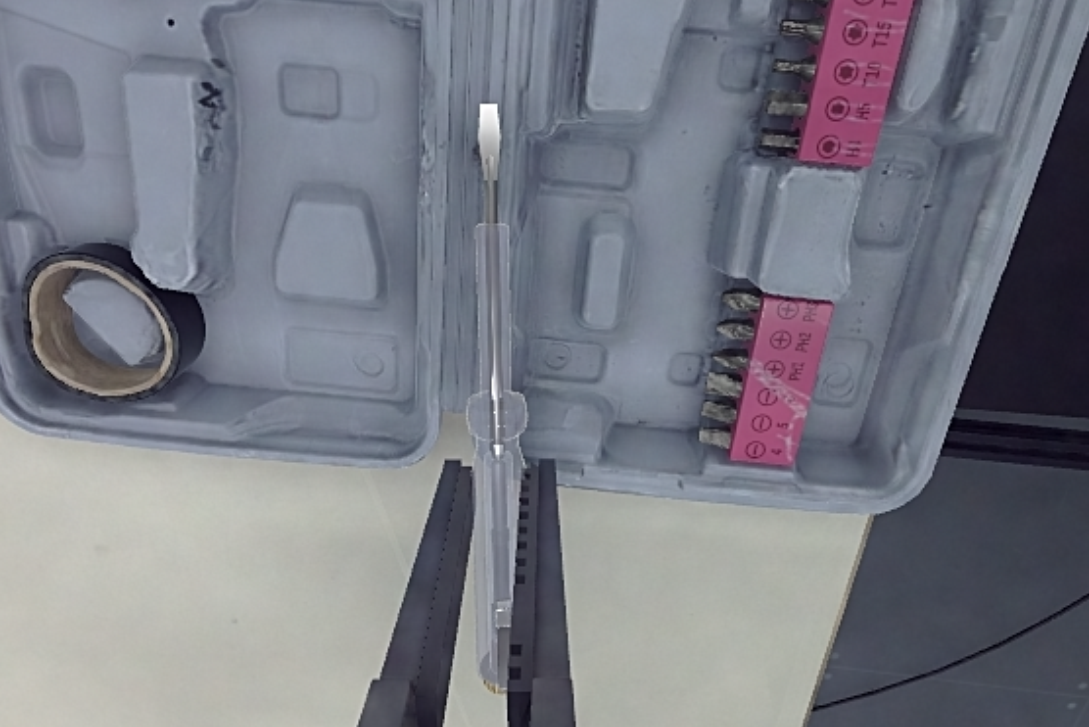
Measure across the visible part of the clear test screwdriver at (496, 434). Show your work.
Actual span ≈ 13.0 cm
Endpoints: (496, 104), (496, 693)
Span in the image = 693 - 104 = 589 px
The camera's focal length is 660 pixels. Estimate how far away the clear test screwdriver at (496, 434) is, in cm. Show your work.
Distance = focal length × actual span / span in the image = 660 × 13.0 / 589 = 14.6 cm
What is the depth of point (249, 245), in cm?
17.5
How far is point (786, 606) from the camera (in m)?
0.217
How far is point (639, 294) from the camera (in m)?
0.175
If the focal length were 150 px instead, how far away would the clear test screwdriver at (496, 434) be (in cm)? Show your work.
Distance = focal length × actual span / span in the image = 150 × 13.0 / 589 = 3.3 cm
